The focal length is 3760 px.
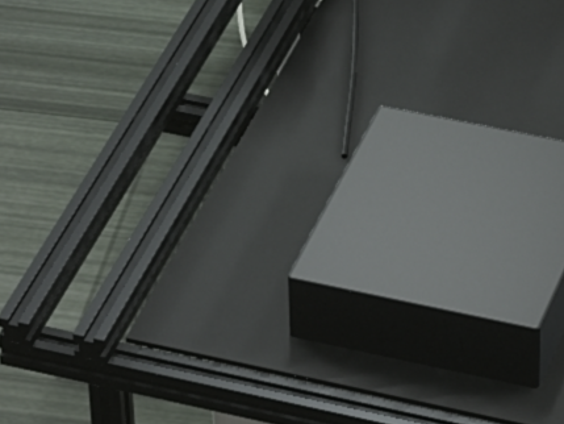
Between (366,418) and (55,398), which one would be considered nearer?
(366,418)

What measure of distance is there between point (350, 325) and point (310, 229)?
0.572 feet

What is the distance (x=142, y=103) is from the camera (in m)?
3.563

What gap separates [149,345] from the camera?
333.2cm

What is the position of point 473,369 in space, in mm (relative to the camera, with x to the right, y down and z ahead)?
(167, 137, 3279)

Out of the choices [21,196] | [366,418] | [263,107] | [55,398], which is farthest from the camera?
[21,196]

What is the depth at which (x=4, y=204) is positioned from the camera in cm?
467.2

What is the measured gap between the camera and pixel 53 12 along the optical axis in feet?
16.370

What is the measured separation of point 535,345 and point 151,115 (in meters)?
0.504

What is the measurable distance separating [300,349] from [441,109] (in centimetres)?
36.8

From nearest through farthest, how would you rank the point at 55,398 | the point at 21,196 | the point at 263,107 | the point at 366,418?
1. the point at 366,418
2. the point at 263,107
3. the point at 55,398
4. the point at 21,196

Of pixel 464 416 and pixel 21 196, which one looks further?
pixel 21 196

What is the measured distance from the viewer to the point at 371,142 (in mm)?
3432

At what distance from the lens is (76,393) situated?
439.2cm

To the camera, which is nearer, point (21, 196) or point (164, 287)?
point (164, 287)

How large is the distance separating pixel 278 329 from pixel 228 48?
5.277 ft

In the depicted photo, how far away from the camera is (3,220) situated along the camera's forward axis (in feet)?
15.248

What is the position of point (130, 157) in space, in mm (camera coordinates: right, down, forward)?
(-141, -51, 3499)

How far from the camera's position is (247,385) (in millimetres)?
3300

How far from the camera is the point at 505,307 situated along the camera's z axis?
10.658ft

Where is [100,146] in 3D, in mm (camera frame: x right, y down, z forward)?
(-230, -82, 4758)

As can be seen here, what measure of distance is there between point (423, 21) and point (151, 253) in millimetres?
456

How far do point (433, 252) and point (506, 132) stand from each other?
0.603 ft
